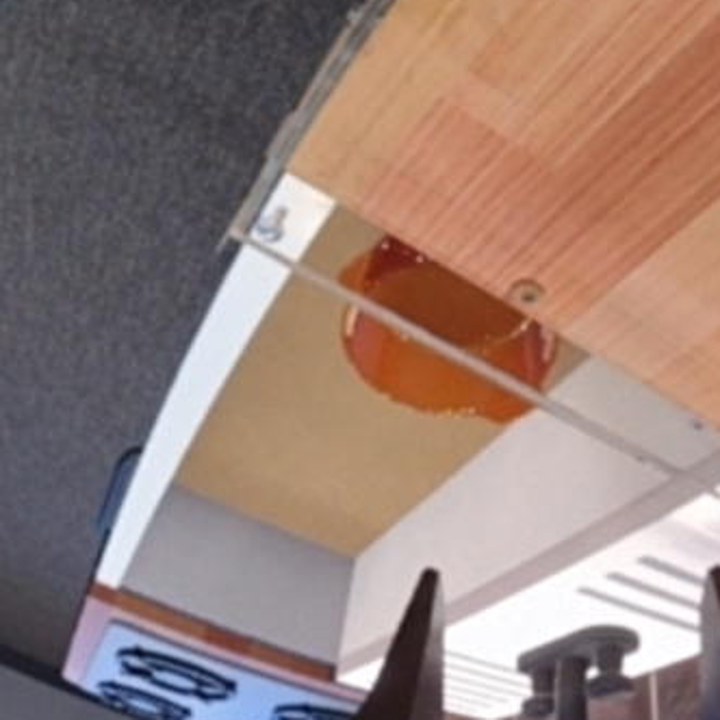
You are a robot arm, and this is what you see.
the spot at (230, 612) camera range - 16.2 in
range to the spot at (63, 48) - 27.9 in
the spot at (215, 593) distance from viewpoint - 16.3 in
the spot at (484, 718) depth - 17.3 in
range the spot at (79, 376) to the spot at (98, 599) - 33.1 in
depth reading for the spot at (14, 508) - 64.7 in
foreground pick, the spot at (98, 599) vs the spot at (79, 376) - the spot at (98, 599)
